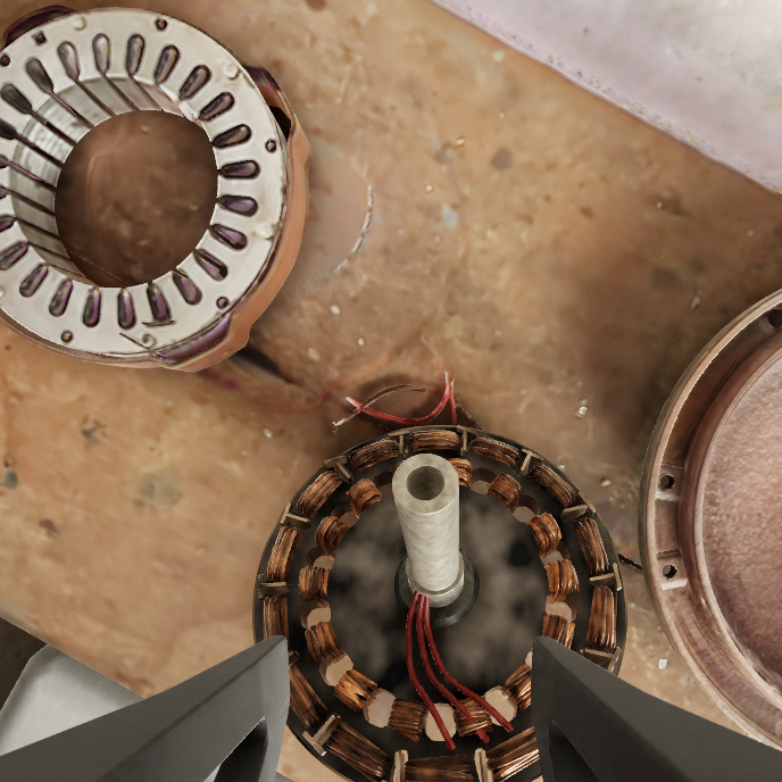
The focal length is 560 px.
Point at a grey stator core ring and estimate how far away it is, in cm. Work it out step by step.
Pixel: (34, 69)
Edges: (19, 336), (207, 31)
Size in the image = sqrt((207 - 19)^2 + (336 - 31)^2) = 358 px
Actual size: about 14.3 cm
Distance from the camera = focal length * actual size / size in the image = 560 * 14.3 / 358 = 22.4 cm
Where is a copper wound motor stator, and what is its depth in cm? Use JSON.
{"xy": [423, 571], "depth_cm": 17.3}
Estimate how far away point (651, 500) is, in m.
0.217
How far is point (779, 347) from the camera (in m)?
0.213
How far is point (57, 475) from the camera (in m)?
0.253
